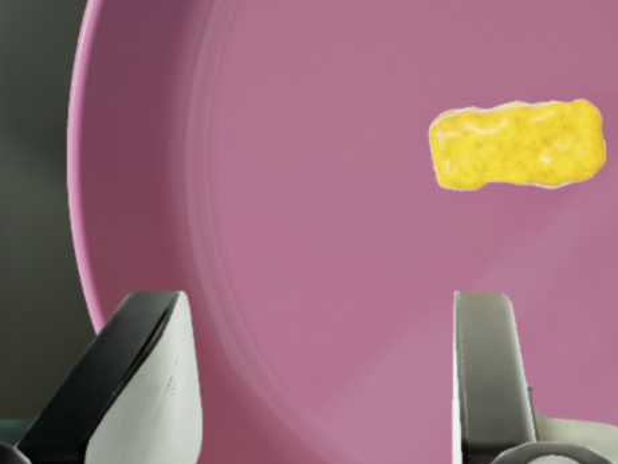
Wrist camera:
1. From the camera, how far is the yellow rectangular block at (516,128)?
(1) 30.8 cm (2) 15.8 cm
2
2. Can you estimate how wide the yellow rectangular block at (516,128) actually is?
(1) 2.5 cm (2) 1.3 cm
2
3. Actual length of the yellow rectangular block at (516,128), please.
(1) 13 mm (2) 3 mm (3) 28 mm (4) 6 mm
3
